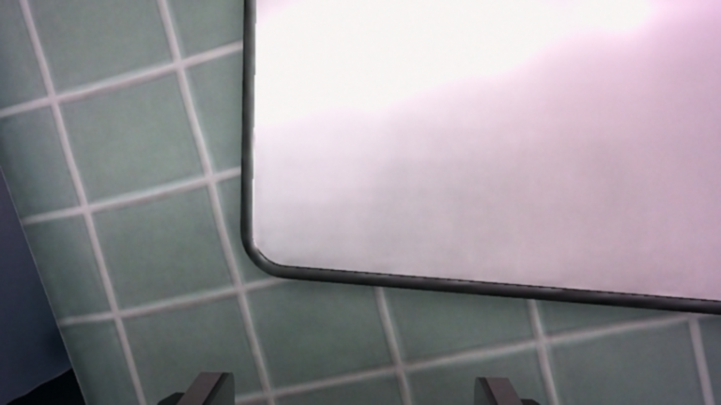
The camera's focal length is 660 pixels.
The estimated depth of the spot at <711, 222> from the camera is 7.8 in.
The horizontal and vertical correction to target the spot at <511, 248> is 1.9 in right and 1.1 in up.
Measured from the fingertips in the gripper frame, the spot at <293, 261> lies 0.9 in left, 0.8 in up and 2.8 in forward.
With the gripper as reference, the spot at <711, 222> sits to the right.
